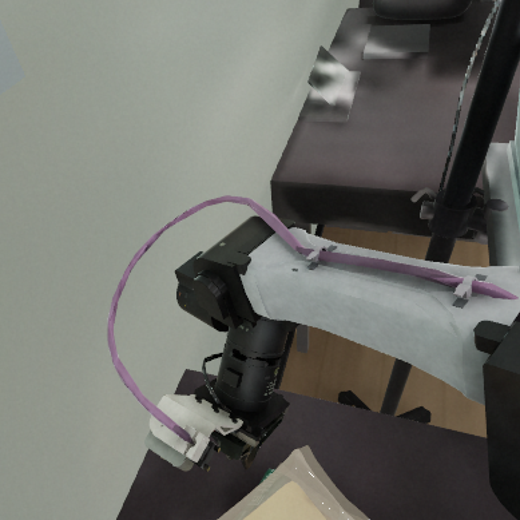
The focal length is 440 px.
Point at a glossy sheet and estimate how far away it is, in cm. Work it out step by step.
Location: (324, 106)
Edges: (307, 82), (354, 95)
Span in the image = sqrt((354 - 307)^2 + (95 - 82)^2) = 49 px
Real span ≈ 13.1 cm
Distance from the camera = focal length * real span / span in the image = 440 * 13.1 / 49 = 117.6 cm
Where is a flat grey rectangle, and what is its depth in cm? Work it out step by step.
Location: (382, 39)
Edges: (367, 41), (428, 41)
Span in the image = 428 - 367 = 61 px
Real span ≈ 17.8 cm
Distance from the camera = focal length * real span / span in the image = 440 * 17.8 / 61 = 128.4 cm
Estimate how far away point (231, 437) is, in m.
0.40
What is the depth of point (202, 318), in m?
0.46
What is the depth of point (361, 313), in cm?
26.8
